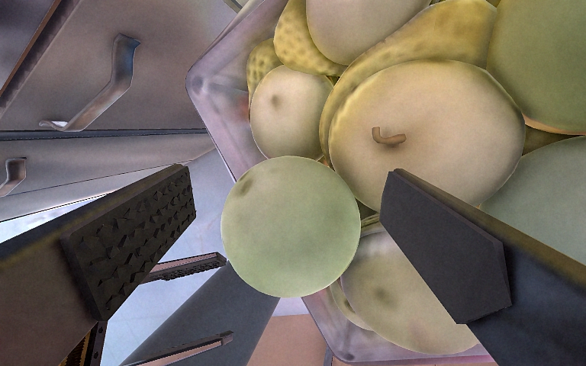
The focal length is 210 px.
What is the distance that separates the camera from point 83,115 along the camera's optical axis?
28.3 centimetres

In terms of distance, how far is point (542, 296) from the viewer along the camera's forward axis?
0.116ft

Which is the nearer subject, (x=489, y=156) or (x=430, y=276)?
(x=430, y=276)

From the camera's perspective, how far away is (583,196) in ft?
0.30

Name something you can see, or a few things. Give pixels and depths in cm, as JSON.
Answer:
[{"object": "cabinet door", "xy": [111, 157], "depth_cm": 58.2}, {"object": "pale green melon", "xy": [281, 228], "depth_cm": 10.6}]

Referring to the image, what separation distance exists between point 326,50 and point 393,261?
0.487ft

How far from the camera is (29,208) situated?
737 millimetres

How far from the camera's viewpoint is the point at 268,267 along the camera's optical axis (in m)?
0.11

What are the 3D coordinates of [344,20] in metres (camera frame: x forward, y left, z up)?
(0.119, -0.030, 0.094)

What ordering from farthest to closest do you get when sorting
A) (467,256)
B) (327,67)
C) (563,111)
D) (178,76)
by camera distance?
(178,76)
(327,67)
(563,111)
(467,256)

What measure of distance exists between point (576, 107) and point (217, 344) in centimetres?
22.5

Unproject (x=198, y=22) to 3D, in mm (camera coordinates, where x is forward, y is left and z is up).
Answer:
(255, 118, 200)

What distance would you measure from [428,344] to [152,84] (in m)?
0.46

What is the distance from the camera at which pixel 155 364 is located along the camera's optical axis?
0.12 meters

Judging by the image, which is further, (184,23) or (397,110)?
(184,23)

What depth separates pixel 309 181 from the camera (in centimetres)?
11.8

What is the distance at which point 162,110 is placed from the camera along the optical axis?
1.443ft

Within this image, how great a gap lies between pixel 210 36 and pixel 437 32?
288 millimetres
